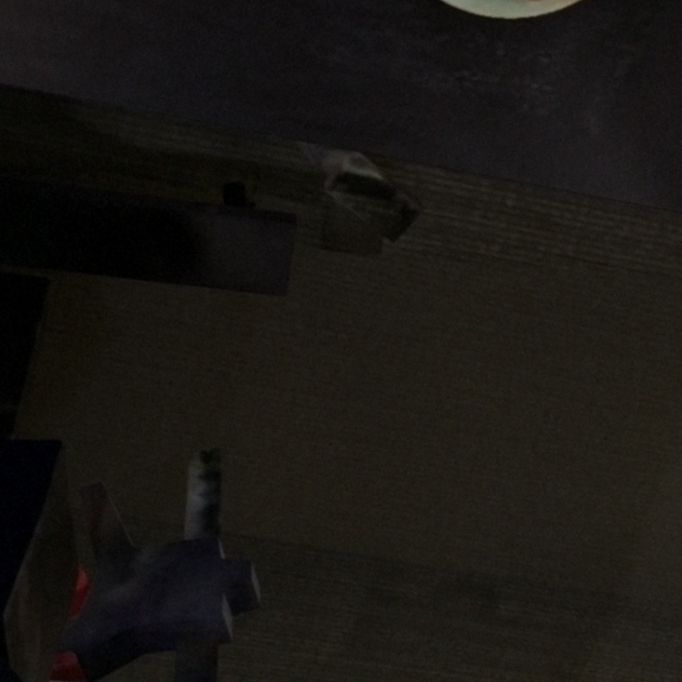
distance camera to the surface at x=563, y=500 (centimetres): 147
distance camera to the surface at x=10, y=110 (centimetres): 121
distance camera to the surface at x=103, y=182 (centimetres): 125
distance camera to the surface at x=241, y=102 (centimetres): 47
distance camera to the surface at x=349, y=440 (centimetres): 141
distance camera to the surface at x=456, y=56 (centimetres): 47
